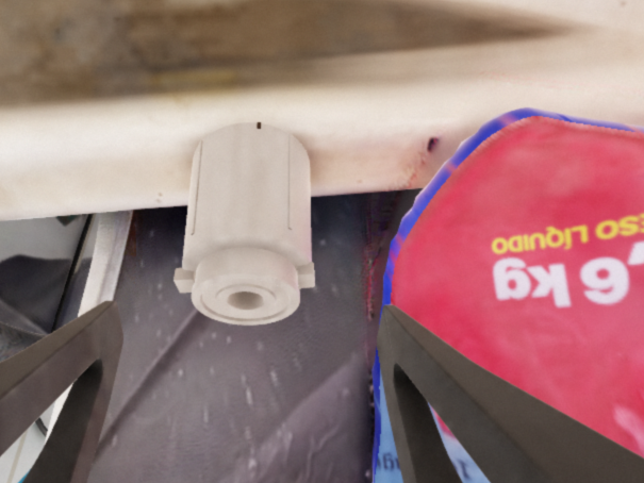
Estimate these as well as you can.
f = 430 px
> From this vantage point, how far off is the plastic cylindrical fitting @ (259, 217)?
13.3 cm
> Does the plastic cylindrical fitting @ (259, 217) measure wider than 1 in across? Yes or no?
yes
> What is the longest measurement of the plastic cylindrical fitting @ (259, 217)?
7.3 cm
